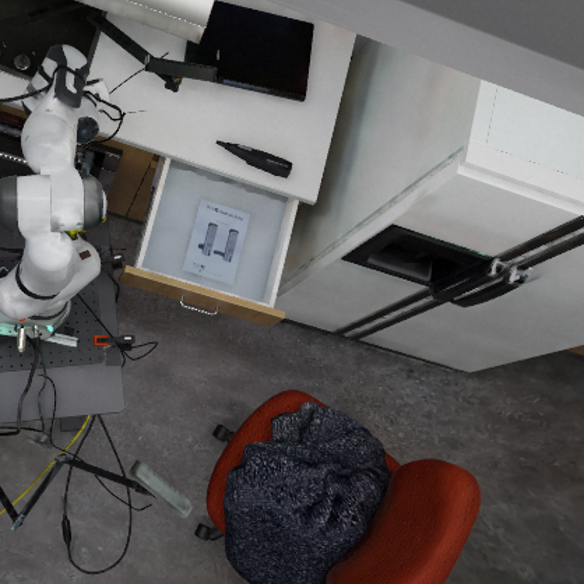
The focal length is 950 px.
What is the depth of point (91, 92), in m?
2.240
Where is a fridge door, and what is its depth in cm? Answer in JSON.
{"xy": [351, 274], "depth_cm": 266.4}
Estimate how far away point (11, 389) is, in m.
2.480
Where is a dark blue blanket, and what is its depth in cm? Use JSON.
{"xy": [309, 510], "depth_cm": 270.7}
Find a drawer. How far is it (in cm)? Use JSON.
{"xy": [166, 245], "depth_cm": 266.4}
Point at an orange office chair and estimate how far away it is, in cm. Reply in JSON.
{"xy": [375, 567], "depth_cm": 261.7}
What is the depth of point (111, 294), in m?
2.580
